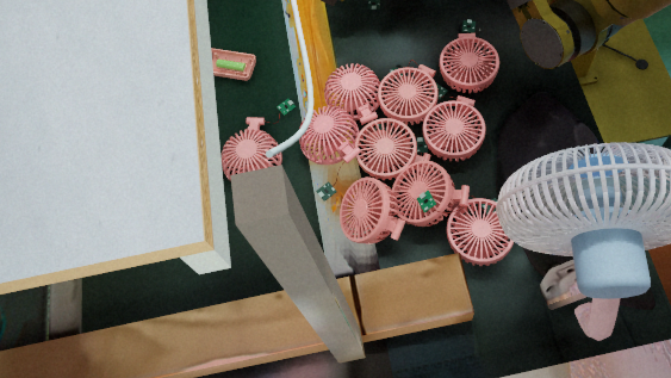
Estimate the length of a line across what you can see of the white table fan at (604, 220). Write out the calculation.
Real size: about 14.9 cm
Endpoints: (533, 160), (645, 255)
Size in the image = sqrt((645 - 533)^2 + (255 - 160)^2) = 147 px
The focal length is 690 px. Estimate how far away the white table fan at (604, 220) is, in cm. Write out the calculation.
Depth = focal length * real size / size in the image = 690 * 14.9 / 147 = 69.9 cm
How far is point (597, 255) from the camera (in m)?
0.70
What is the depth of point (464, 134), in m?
1.02
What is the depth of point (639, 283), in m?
0.68
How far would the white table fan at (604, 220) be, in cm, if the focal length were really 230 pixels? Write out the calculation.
Depth = focal length * real size / size in the image = 230 * 14.9 / 147 = 23.3 cm
